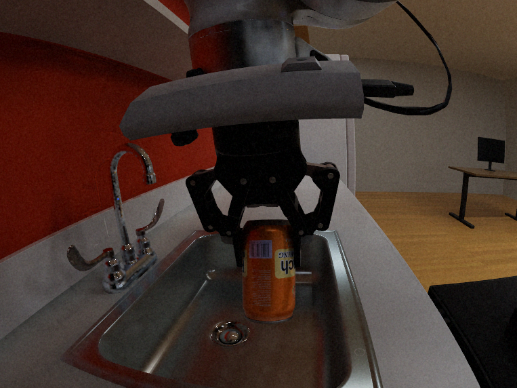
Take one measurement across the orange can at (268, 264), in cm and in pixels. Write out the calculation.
True size: about 10.3 cm
Opposite edges: (268, 219), (268, 324)
Size in the image = 324 - 219 = 105 px
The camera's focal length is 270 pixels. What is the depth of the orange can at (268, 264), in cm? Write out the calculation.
Depth = focal length * true size / size in the image = 270 * 10.3 / 105 = 26.5 cm
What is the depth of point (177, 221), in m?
0.79
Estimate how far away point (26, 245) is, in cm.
34.5
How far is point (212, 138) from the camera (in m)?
1.29
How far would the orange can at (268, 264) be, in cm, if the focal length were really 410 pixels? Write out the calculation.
Depth = focal length * true size / size in the image = 410 * 10.3 / 105 = 40.2 cm
